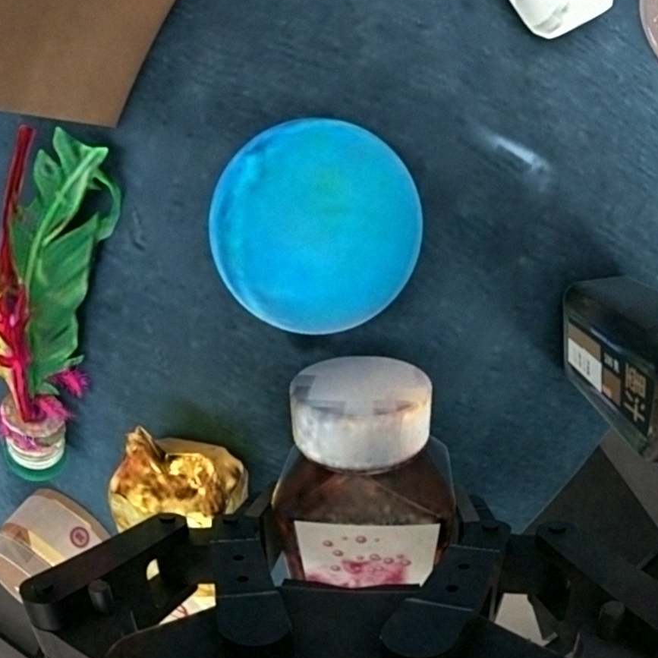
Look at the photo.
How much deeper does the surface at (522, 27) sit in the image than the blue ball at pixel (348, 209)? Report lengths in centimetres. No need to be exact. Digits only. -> 2
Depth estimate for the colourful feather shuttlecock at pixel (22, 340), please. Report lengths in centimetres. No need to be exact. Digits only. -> 15
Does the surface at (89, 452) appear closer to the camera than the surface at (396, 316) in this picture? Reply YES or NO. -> NO.
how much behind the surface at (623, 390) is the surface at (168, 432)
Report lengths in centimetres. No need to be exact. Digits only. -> 9
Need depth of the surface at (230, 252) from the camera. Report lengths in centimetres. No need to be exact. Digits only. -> 10
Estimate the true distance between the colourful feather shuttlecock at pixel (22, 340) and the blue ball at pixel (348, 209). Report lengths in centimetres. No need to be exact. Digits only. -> 15
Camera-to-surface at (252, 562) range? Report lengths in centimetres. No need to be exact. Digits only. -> 8
